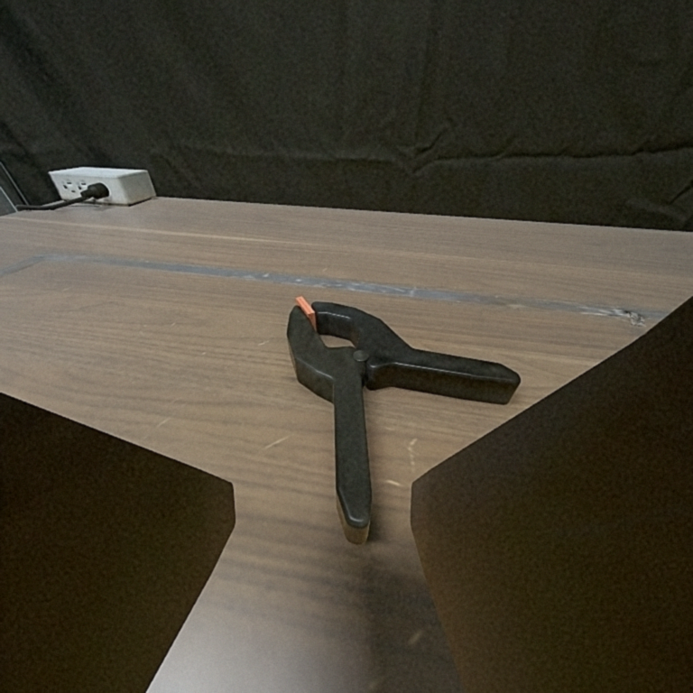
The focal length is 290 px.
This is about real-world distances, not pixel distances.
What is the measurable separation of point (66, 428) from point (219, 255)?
0.360 meters

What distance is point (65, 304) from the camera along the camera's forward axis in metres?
0.263

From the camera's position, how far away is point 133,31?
1.329 ft

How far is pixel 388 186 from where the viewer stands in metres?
0.470

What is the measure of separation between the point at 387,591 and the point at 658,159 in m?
0.613

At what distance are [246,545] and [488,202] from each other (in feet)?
1.780

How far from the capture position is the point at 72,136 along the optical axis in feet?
1.692

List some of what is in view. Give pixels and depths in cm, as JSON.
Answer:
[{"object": "big clip", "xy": [334, 375], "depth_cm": 16.4}, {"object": "white power outlet box", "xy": [99, 180], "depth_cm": 48.2}]

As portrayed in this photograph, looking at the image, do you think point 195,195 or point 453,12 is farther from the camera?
point 195,195

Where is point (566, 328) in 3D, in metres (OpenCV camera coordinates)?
(0.181, -0.014, 0.239)

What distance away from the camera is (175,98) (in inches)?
17.59

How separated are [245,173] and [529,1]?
1.389 ft

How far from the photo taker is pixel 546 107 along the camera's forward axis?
1.257ft

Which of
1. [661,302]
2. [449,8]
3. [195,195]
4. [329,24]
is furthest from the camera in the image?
[195,195]

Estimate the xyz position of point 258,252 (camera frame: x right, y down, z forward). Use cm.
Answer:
(-10.8, -11.6, 35.7)

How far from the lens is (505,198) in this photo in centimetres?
45.8

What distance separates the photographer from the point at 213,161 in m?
0.494

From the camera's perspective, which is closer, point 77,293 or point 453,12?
point 77,293
